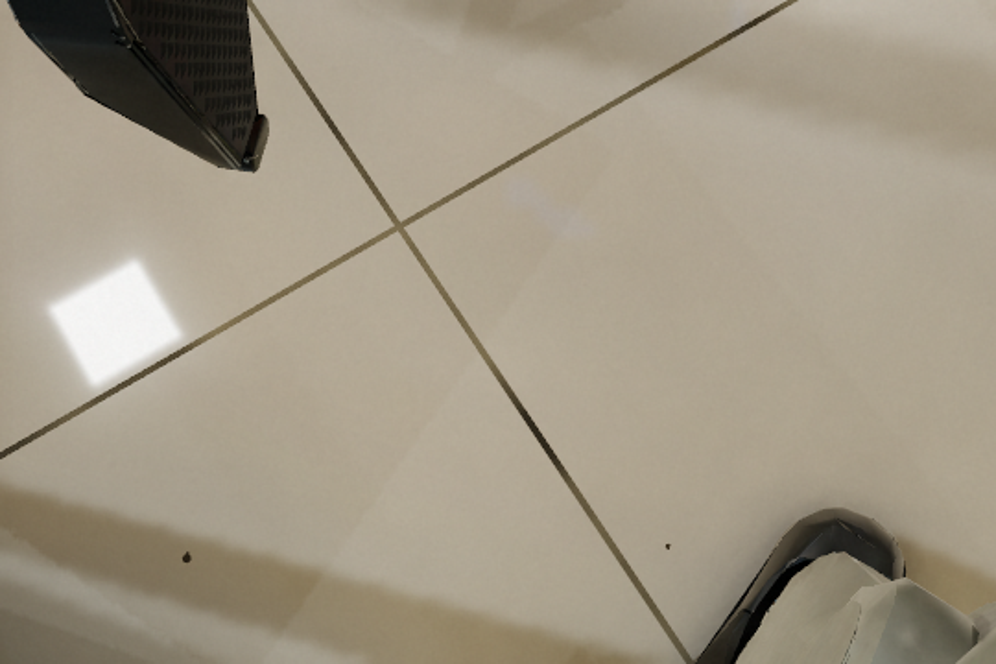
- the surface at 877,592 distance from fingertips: 14.1 cm.
